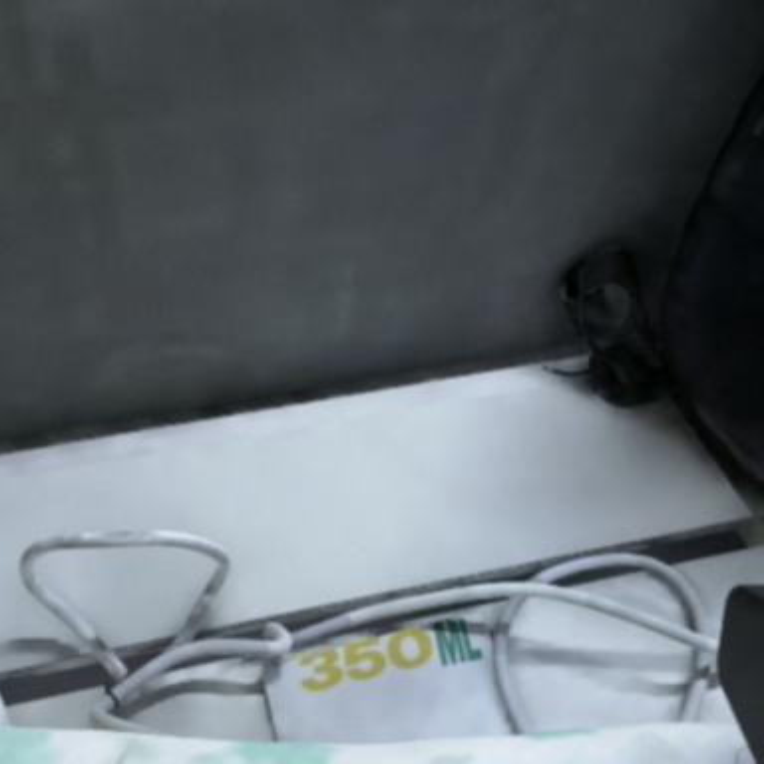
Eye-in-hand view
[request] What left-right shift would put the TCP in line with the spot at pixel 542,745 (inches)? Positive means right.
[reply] +1.1
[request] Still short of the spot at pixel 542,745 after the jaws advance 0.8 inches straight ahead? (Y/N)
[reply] N
